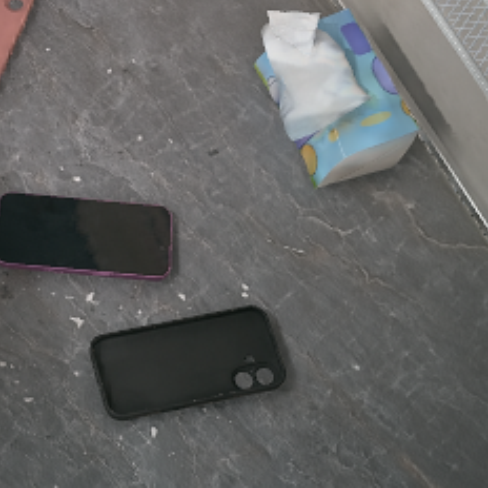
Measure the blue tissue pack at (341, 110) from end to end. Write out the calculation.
Physical span ≈ 15.4 cm
Endpoints: (291, 12), (374, 172)
Span in the image = √((374 - 291)² + (172 - 12)²) = 180 px
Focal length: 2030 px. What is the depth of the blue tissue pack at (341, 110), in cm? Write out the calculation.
Distance from the camera = focal length · physical span / span in the image = 2030 · 15.4 / 180 = 173.7 cm
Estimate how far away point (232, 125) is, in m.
1.774
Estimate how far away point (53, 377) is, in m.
1.638
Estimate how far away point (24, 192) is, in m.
1.728
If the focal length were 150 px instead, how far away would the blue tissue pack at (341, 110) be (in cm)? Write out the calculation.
Distance from the camera = focal length · physical span / span in the image = 150 · 15.4 / 180 = 12.8 cm
